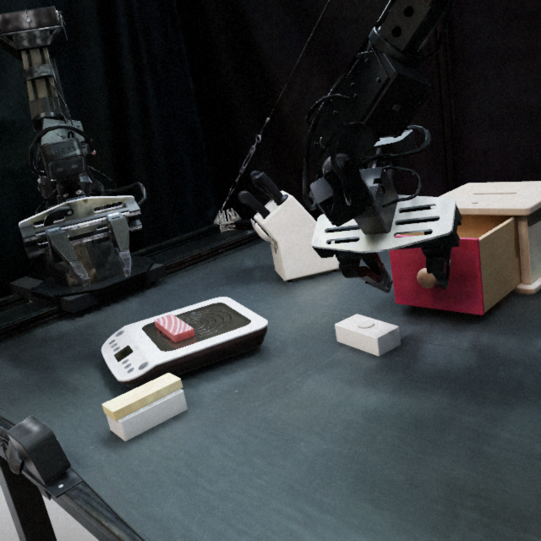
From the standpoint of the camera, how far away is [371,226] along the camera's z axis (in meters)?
0.572

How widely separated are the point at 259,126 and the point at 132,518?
96.5cm

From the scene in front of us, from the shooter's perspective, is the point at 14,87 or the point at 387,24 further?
the point at 14,87

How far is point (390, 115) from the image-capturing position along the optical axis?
0.439m

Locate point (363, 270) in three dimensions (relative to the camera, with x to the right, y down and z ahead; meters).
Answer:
(0.100, 0.000, 0.635)

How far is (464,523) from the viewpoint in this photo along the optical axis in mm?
380

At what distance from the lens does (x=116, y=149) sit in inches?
47.75

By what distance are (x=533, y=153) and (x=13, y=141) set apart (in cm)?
94.7

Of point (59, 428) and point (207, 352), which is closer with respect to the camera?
point (59, 428)

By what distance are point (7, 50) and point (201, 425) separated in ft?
2.343

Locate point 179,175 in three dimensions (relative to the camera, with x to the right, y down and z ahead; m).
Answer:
(-0.205, -0.214, 1.317)

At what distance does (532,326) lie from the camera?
2.083ft

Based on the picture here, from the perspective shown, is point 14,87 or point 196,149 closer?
point 14,87

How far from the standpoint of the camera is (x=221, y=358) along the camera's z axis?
26.38 inches

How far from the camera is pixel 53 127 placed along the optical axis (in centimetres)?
67.1

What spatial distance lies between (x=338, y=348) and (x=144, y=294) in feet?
1.476

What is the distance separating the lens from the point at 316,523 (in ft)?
1.322
